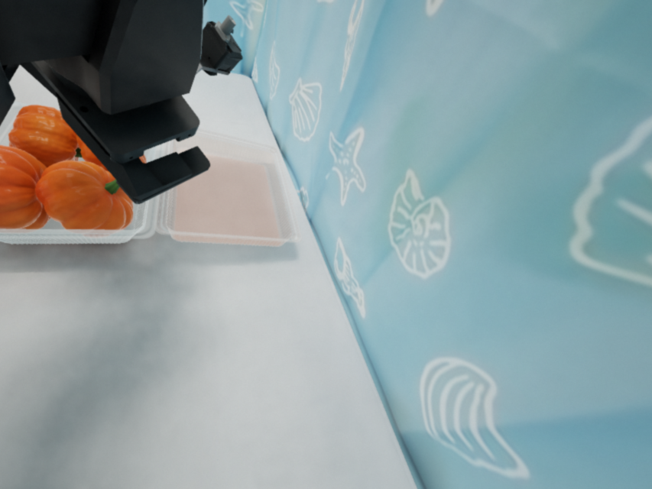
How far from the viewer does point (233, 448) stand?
241 mm

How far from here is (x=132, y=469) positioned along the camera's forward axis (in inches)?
8.23

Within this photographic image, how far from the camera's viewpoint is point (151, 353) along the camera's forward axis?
0.260 m

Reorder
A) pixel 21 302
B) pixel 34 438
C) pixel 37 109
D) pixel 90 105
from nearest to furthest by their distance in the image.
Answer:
pixel 90 105
pixel 34 438
pixel 21 302
pixel 37 109

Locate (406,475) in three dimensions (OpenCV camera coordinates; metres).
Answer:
(0.081, 0.242, 0.281)

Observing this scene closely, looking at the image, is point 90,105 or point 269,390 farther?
point 269,390

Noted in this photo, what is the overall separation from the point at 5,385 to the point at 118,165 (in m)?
0.222

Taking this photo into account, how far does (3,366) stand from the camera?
21.5 centimetres

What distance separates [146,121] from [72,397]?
24.5cm

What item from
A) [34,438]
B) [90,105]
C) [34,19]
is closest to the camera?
[34,19]

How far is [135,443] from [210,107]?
589 millimetres

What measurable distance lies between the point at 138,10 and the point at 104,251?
29.8 cm

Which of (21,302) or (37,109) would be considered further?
(37,109)

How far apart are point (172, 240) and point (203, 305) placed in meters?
0.105

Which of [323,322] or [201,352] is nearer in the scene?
[201,352]

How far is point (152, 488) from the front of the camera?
20.7 centimetres

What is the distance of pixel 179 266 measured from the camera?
0.325 meters

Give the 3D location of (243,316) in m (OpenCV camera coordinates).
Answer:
(-0.105, 0.088, 0.317)

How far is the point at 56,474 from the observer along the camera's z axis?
7.56 inches

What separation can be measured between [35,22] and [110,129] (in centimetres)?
7.3

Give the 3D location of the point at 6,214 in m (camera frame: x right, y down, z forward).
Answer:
(-0.309, -0.029, 0.237)

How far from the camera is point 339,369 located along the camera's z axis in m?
0.322

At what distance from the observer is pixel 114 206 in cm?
28.1
